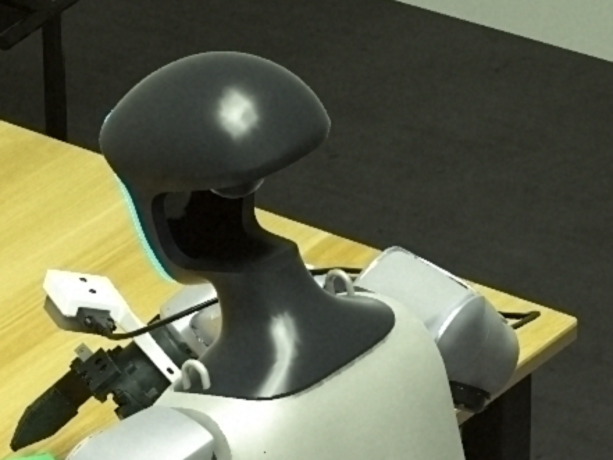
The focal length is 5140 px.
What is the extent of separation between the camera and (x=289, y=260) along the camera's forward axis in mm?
3242

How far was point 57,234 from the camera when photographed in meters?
4.040

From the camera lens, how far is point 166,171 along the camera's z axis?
3.190m

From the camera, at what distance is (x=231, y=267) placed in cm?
323.8

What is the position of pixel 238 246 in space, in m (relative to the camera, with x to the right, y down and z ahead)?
(-0.043, 0.011, 3.280)

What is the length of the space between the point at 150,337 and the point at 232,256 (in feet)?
1.194

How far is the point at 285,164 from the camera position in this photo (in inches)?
125.20

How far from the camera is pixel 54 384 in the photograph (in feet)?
12.076

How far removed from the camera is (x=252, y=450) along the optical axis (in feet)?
10.466

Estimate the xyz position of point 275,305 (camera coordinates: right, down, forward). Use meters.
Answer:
(-0.019, 0.047, 3.229)

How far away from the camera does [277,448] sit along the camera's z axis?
10.480 ft

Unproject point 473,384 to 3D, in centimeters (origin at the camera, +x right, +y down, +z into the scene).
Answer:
(11.5, 10.6, 353.5)

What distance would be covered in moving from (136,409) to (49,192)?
0.506 meters

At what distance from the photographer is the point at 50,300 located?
3.605 metres

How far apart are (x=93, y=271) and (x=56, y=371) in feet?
0.506
